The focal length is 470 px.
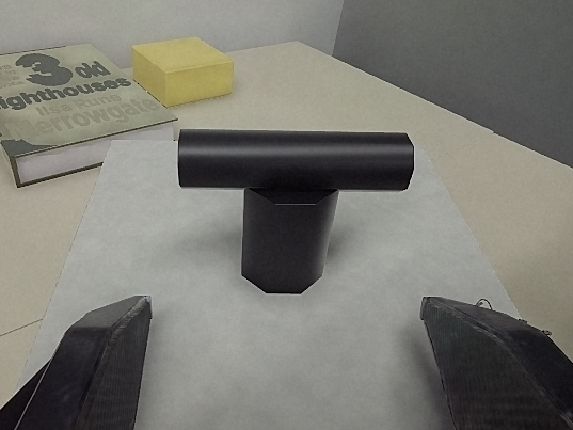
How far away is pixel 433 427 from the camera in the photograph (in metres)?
0.099

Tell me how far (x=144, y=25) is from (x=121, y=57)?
0.189ft

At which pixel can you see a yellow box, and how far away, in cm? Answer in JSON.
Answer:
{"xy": [166, 68], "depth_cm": 54.0}

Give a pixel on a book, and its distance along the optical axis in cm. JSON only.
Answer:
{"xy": [62, 113], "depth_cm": 45.1}

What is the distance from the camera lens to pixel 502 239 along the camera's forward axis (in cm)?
44.1

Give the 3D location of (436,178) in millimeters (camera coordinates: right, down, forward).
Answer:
(52, -13, 171)

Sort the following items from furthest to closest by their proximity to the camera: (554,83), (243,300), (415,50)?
(415,50) → (554,83) → (243,300)

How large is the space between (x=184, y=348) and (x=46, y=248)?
29.3 cm

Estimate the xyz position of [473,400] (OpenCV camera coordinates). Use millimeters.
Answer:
(32, 32, 85)

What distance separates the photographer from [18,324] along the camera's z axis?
29.1cm

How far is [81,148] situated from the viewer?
42.5cm

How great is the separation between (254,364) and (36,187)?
378 mm

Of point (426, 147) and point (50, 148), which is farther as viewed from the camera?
point (426, 147)

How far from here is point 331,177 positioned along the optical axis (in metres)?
0.105

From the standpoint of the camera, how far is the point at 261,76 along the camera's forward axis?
679 mm

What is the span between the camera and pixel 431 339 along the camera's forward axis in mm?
102

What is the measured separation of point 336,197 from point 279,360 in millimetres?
40

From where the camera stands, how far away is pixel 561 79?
793 millimetres

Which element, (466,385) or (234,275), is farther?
(234,275)
